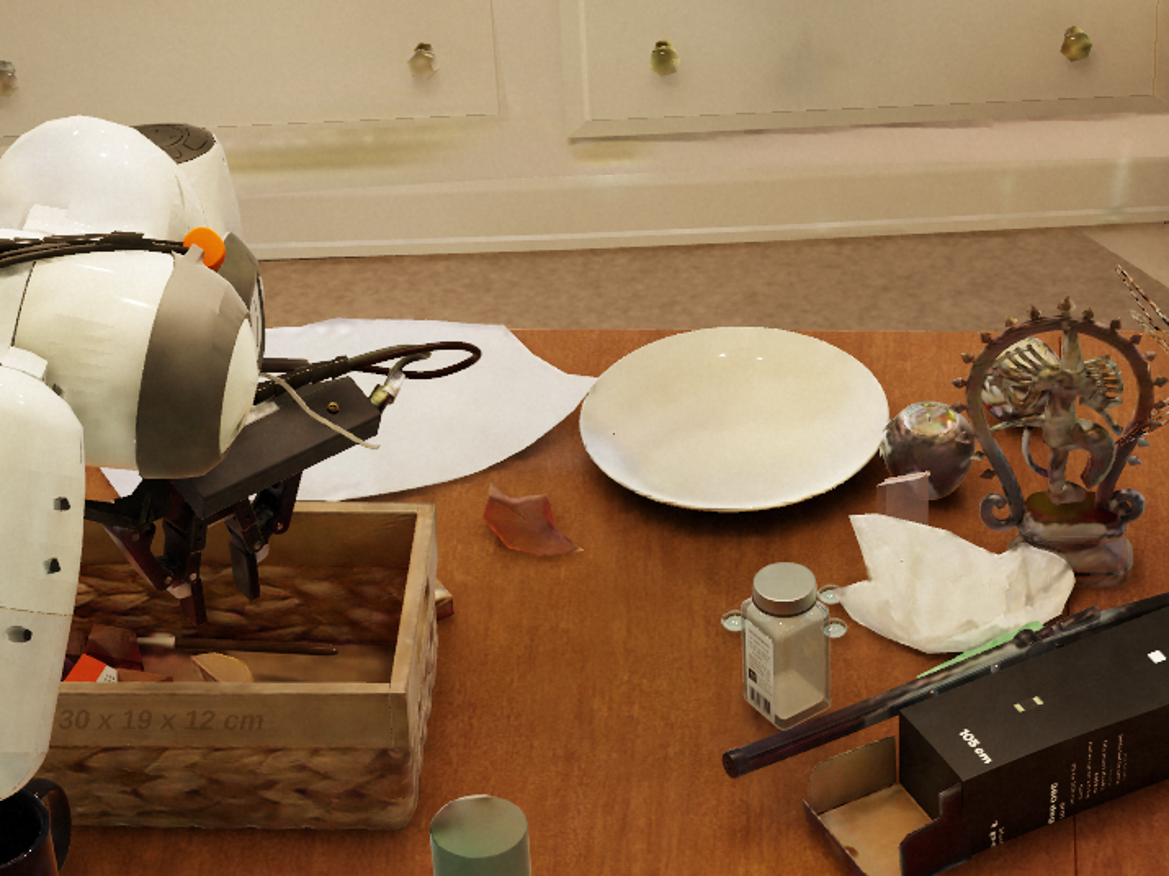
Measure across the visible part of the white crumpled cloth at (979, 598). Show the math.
Physical span ≈ 13.3 cm
Endpoints: (868, 576), (1060, 614)
Apparent span = sqrt((1060 - 868)^2 + (614 - 576)^2) = 196 px
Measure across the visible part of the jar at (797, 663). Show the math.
Physical span ≈ 5.9 cm
Endpoints: (742, 663), (830, 663)
Apparent span = 830 - 742 = 88 px
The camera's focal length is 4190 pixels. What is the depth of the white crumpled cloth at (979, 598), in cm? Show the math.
Distance from the camera = focal length * physical span / apparent span = 4190 * 13.3 / 196 = 284.3 cm
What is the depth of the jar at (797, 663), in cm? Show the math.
Distance from the camera = focal length * physical span / apparent span = 4190 * 5.9 / 88 = 280.9 cm
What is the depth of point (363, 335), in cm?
307.4
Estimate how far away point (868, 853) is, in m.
2.661
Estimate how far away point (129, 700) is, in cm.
261.6
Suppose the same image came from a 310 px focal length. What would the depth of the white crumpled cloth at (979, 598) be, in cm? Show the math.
Distance from the camera = focal length * physical span / apparent span = 310 * 13.3 / 196 = 21.0 cm
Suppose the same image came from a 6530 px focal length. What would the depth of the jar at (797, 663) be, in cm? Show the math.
Distance from the camera = focal length * physical span / apparent span = 6530 * 5.9 / 88 = 437.8 cm
